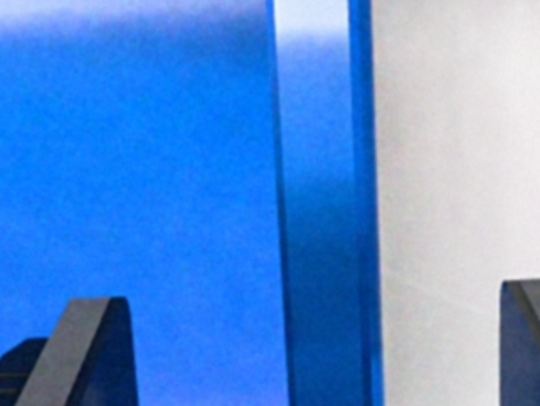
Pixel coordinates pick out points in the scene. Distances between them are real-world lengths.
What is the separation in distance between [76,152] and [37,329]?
50 mm

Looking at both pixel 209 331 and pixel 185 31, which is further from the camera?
pixel 209 331

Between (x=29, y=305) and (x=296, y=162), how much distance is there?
20.0 cm

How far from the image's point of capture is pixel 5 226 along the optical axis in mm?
327

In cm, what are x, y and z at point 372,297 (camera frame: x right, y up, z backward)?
(1.5, -1.3, -17.8)

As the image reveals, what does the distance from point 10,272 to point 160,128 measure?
2.20 inches

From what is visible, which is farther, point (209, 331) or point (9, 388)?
point (209, 331)

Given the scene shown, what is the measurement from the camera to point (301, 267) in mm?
151

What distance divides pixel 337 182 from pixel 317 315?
17 millimetres

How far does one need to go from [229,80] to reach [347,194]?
0.169 metres

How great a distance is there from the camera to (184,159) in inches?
12.62

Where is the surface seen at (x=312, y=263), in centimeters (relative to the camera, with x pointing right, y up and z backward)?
(0.5, -0.7, -15.1)

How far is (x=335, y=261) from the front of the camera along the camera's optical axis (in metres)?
0.151

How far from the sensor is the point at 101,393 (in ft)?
0.450

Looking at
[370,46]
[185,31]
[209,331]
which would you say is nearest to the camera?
[370,46]

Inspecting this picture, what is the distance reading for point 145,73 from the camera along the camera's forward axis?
12.38 inches

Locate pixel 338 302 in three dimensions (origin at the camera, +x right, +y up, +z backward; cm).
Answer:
(0.8, -1.2, -15.3)

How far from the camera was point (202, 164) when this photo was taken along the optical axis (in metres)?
0.321

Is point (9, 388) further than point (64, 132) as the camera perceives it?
No

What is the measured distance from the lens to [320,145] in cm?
14.7

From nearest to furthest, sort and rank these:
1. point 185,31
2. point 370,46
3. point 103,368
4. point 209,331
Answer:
point 103,368 < point 370,46 < point 185,31 < point 209,331

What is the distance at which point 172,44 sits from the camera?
31.2cm
